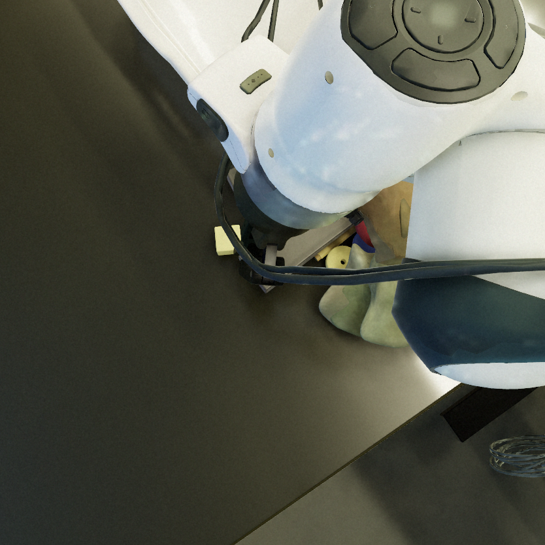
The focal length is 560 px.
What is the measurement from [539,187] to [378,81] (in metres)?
0.095

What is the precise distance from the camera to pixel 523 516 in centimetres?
128.2

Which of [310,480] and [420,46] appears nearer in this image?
[420,46]

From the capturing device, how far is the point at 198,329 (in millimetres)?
607

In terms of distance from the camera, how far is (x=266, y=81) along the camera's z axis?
0.349 metres

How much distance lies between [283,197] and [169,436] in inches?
14.19

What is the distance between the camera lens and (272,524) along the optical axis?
49.81 inches

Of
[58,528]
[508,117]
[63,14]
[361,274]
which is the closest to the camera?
[508,117]

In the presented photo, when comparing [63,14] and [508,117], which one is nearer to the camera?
[508,117]

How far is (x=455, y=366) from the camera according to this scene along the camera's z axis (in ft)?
0.870

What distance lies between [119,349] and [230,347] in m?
0.120

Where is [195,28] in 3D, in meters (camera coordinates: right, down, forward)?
(-0.092, -0.292, 0.661)

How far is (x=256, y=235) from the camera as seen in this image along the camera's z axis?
44.8 centimetres

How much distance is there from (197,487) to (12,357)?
0.797 feet

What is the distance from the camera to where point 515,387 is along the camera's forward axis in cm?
27.4

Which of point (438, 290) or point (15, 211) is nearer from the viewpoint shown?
point (438, 290)

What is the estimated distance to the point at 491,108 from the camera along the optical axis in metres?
0.228

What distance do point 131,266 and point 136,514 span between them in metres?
0.261

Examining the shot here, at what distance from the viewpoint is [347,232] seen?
62.1 centimetres

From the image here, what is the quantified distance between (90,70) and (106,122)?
7.0 cm

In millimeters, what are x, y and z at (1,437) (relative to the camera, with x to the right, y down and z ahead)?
(-286, 174, 583)

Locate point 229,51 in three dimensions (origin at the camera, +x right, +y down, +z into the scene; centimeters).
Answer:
(-2.8, -14.2, 35.6)

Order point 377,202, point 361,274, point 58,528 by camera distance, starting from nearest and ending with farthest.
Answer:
point 361,274
point 377,202
point 58,528
